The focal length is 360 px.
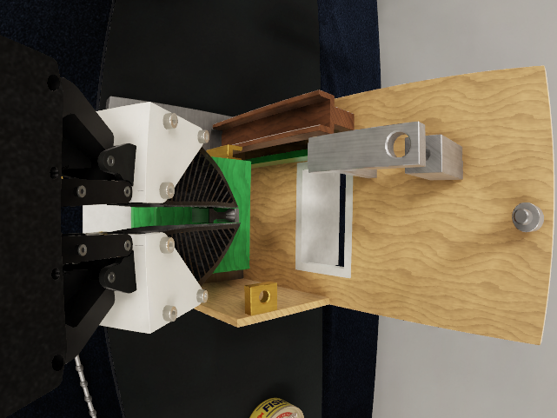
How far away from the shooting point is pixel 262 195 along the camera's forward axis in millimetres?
353

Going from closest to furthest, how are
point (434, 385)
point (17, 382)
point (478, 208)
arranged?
point (17, 382) → point (478, 208) → point (434, 385)

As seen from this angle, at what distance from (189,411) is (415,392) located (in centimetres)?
47.9

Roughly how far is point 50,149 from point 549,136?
9.14 inches

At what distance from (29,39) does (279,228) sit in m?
0.29

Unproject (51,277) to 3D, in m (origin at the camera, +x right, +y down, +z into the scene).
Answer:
(-0.055, 0.015, 0.073)

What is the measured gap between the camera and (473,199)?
0.20 m

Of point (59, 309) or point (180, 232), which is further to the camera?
point (180, 232)

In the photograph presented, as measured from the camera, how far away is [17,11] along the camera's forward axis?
0.22m

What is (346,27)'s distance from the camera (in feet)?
1.73

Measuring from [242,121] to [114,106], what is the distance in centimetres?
11.7

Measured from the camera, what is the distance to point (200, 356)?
1.153ft

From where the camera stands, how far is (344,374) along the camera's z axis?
0.53 meters

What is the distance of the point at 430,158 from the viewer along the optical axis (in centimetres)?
18.7

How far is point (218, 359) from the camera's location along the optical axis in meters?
0.37

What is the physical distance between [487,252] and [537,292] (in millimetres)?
41

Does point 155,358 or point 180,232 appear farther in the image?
point 155,358

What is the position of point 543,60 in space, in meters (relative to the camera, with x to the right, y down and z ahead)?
(0.429, -0.264, 0.442)

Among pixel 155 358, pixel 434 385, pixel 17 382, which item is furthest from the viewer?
pixel 434 385

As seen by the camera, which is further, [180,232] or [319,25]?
[319,25]

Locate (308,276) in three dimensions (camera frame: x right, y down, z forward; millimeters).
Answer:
(26, 59, 305)

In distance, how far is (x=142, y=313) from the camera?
0.13 meters

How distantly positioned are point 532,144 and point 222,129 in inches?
10.83
